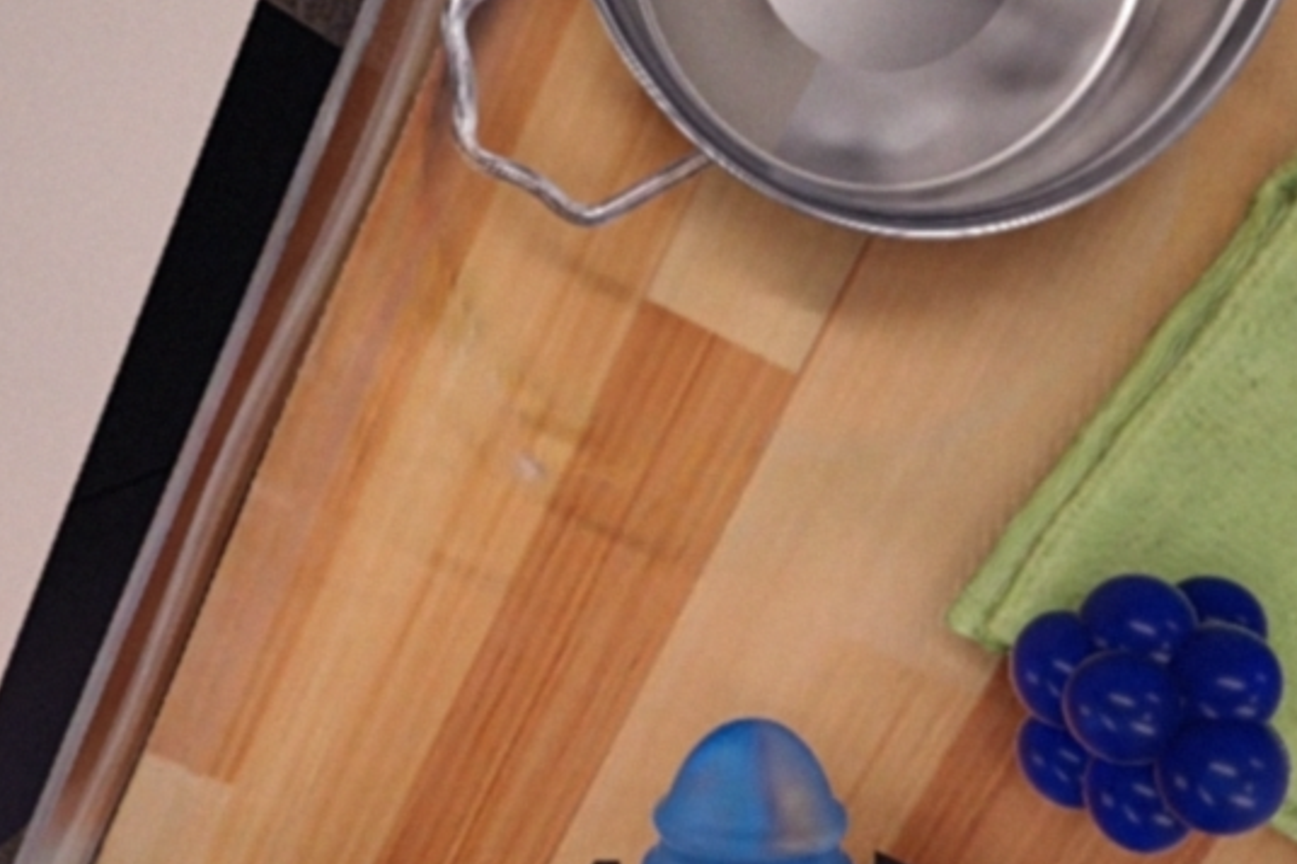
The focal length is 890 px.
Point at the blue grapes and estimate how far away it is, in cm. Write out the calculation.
Position in the image: (1114, 720)
Opposite edges: (1138, 573), (1160, 854)
Size in pixels = √((1160 - 1138)² + (854 - 573)²) = 282 px
Actual size ≈ 4.2 cm
Depth = focal length · actual size / size in pixels = 890 · 4.2 / 282 = 13.3 cm
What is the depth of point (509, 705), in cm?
16.5
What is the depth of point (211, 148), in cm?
30.0
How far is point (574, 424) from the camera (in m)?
0.155
